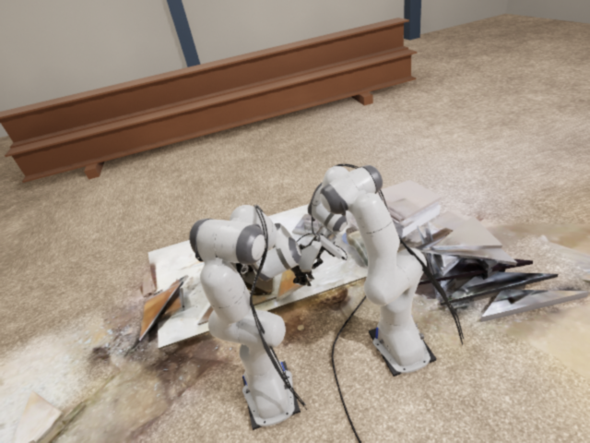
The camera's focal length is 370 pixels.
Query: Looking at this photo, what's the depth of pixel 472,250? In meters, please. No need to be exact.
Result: 1.5 meters.
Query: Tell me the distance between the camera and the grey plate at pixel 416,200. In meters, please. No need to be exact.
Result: 1.9 meters.
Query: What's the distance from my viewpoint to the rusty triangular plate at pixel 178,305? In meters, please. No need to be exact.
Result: 1.7 meters.
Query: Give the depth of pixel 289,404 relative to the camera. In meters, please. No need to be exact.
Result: 1.3 meters.
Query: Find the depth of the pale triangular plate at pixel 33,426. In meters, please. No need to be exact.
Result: 1.4 meters.
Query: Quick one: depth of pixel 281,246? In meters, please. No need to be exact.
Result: 1.3 meters.
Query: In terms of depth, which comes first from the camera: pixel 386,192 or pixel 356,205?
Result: Pixel 356,205.
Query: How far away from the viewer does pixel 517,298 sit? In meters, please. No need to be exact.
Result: 1.5 meters.
